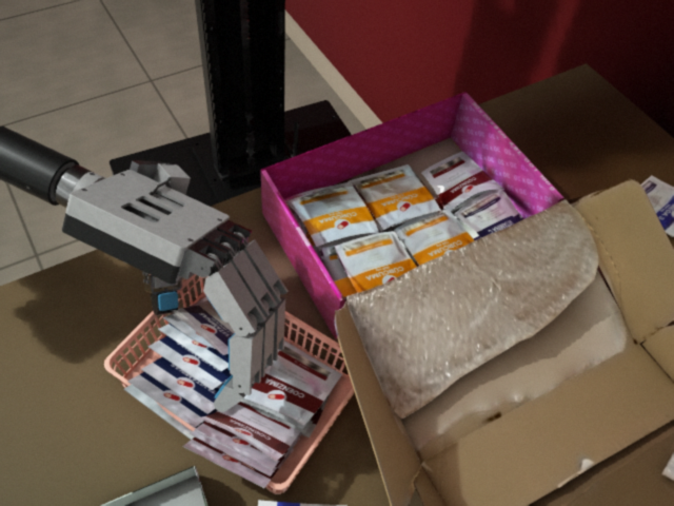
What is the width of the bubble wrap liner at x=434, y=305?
12.4 centimeters
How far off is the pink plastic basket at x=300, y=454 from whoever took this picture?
70.3 centimeters
